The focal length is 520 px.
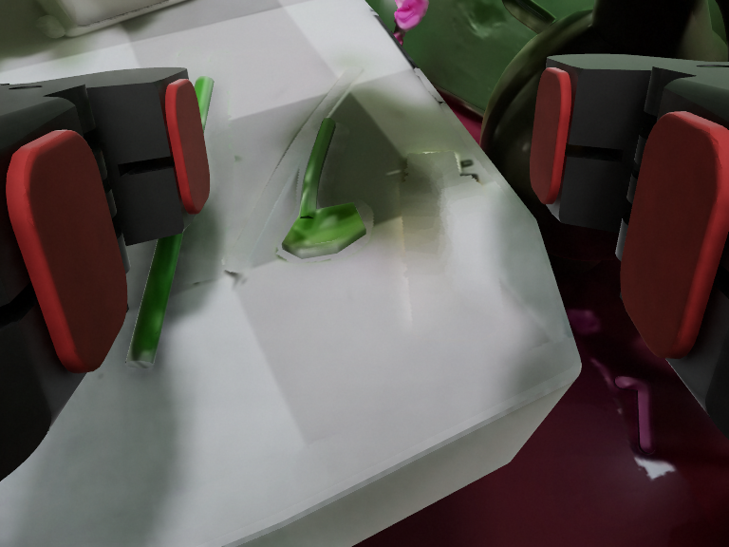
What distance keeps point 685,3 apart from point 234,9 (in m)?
0.258

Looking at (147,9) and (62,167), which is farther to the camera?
(147,9)

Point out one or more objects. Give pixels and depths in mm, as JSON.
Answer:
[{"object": "bent purple rod", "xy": [642, 405], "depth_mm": 420}]

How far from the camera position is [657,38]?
0.319 m

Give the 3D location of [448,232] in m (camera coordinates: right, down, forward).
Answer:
(0.030, -0.015, 0.189)

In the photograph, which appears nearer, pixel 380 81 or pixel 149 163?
pixel 149 163

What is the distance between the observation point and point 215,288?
0.175 m

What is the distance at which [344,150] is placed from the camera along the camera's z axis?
215mm

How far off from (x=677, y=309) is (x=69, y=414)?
0.153 metres

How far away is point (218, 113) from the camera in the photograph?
228 mm

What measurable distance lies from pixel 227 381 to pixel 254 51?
0.570 feet

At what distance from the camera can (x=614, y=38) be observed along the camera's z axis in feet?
1.094

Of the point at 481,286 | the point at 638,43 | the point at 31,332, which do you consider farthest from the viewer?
the point at 638,43

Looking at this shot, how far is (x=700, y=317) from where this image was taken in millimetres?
70

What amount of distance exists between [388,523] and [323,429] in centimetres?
8.6

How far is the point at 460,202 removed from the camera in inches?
7.79

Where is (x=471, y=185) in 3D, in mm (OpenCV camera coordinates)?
(42, -34, 203)

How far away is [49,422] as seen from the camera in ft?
0.231
